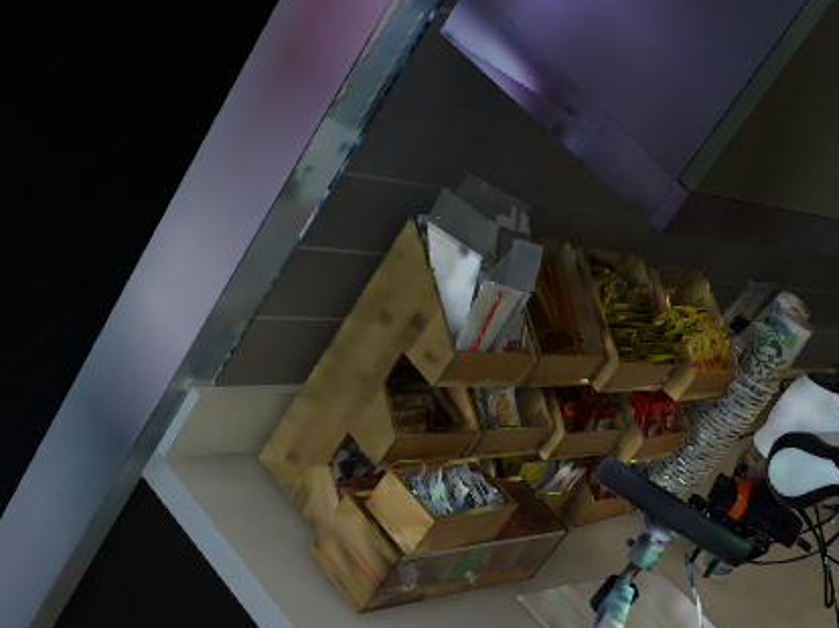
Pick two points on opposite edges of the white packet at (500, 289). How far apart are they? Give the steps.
Actual size ≈ 13.3 cm
Edges: (463, 350), (522, 255)
Size in pixels = √((522 − 463)² + (350 − 255)²) = 112 px
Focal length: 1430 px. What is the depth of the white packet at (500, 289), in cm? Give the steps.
Distance = focal length × actual size / size in pixels = 1430 × 13.3 / 112 = 169.8 cm
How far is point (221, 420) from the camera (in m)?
1.734
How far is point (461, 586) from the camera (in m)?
1.854
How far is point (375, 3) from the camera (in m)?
1.425
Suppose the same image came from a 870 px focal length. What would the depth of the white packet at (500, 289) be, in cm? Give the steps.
Distance = focal length × actual size / size in pixels = 870 × 13.3 / 112 = 103.3 cm
